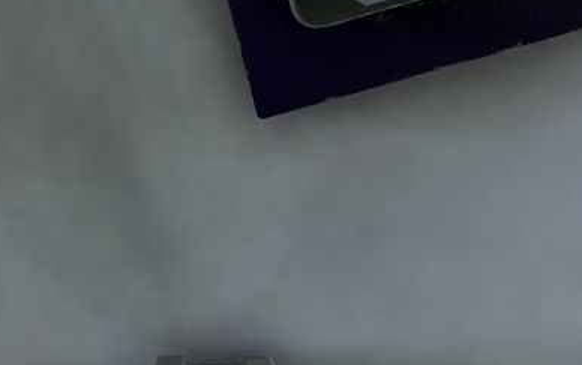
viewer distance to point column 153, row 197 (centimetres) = 19.0
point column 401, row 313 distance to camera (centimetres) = 20.2
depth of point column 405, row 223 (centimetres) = 19.7
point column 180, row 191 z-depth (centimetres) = 19.1
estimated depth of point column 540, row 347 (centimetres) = 20.7
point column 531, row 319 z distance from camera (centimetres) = 20.5
